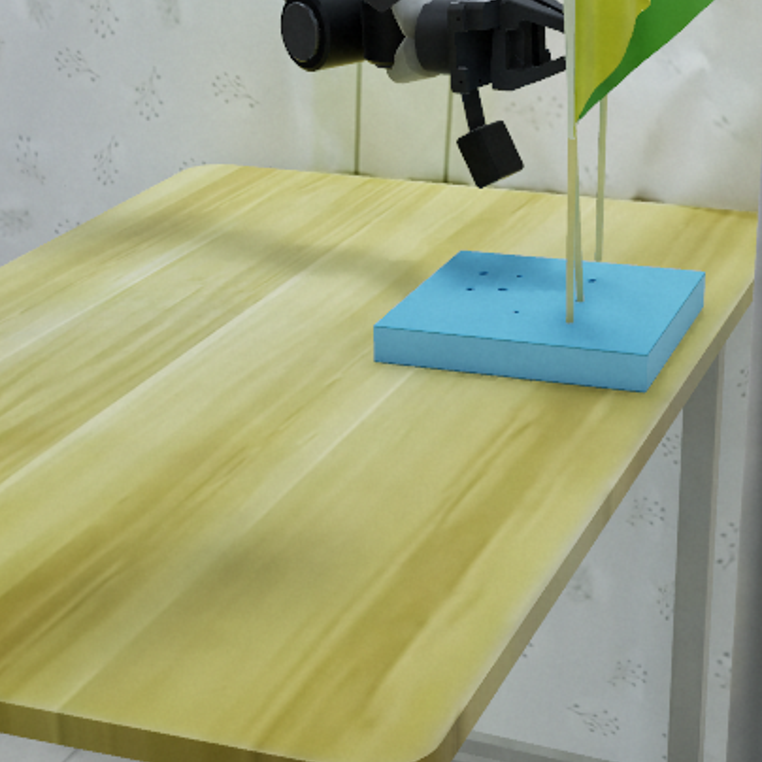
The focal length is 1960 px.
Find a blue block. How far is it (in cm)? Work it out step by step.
Position in the image: (463, 308)
Endpoints: (394, 307), (686, 333)
Apparent size = sqrt((686 - 394)^2 + (333 - 307)^2) = 293 px
True size: about 21.0 cm
Distance from the camera = focal length * true size / apparent size = 1960 * 21.0 / 293 = 140.5 cm
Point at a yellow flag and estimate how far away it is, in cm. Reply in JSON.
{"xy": [612, 21], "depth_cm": 120.1}
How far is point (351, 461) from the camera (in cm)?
122.1
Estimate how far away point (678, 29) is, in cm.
125.0
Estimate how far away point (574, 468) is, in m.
1.20
